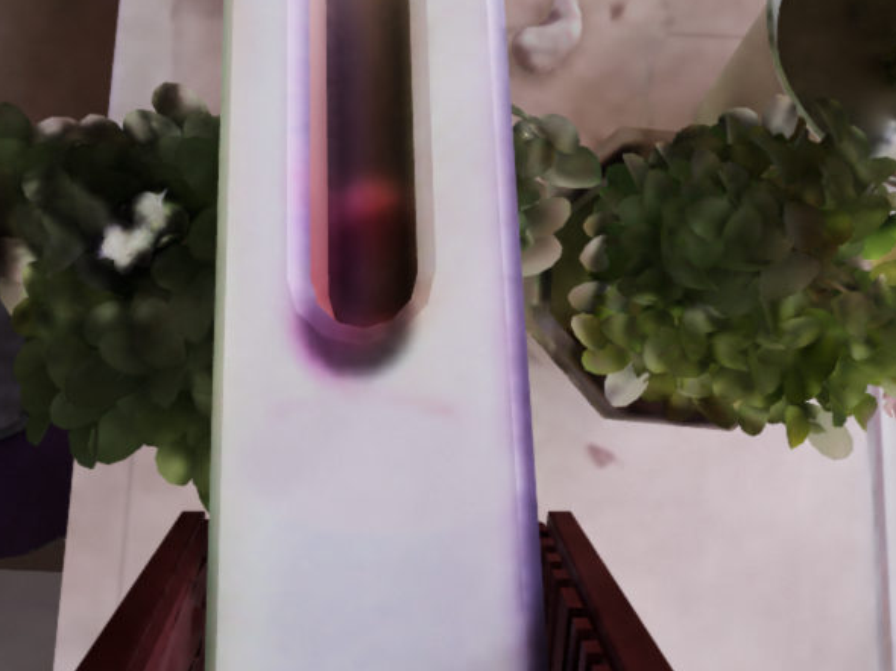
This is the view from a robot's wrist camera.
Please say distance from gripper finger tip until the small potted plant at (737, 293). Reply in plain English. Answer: Distance from the claw tips to the small potted plant at (737, 293) is estimated at 287 millimetres.
